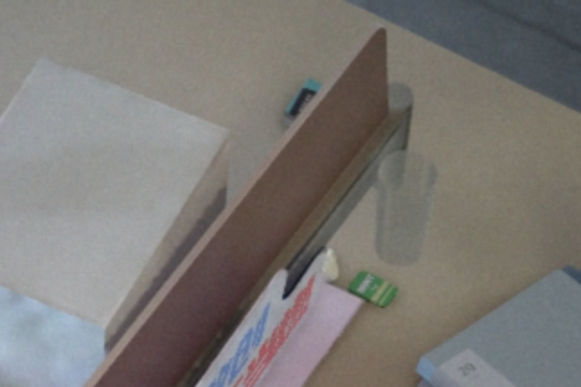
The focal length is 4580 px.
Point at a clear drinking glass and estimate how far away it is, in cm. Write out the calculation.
Pixel: (412, 177)
Edges: (376, 206), (431, 209)
Apparent size = sqrt((431 - 376)**2 + (209 - 206)**2) = 55 px
Actual size ~ 5.8 cm
Distance from the camera = focal length * actual size / apparent size = 4580 * 5.8 / 55 = 483.0 cm
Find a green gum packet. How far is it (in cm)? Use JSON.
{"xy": [373, 287], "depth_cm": 485.4}
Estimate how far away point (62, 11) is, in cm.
509.5
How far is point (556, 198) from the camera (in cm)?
493.8
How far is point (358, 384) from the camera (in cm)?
478.2
